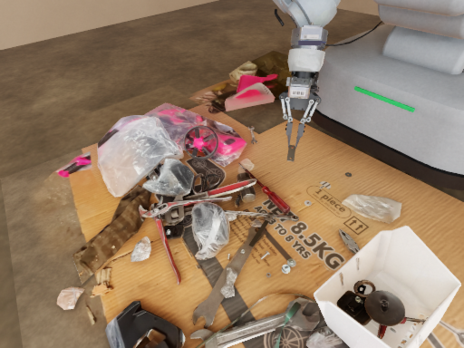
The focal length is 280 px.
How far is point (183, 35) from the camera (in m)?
1.928
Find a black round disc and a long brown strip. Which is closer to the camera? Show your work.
Black round disc: at (382, 307), depth ≈ 47.4 cm
Long brown strip: at (115, 229), depth ≈ 69.0 cm
Compare the depths: 47.4 < 69.0
Answer: black round disc
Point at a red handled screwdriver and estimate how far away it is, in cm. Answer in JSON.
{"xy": [285, 210], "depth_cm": 71.6}
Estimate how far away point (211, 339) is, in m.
0.507
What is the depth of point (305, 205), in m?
0.745
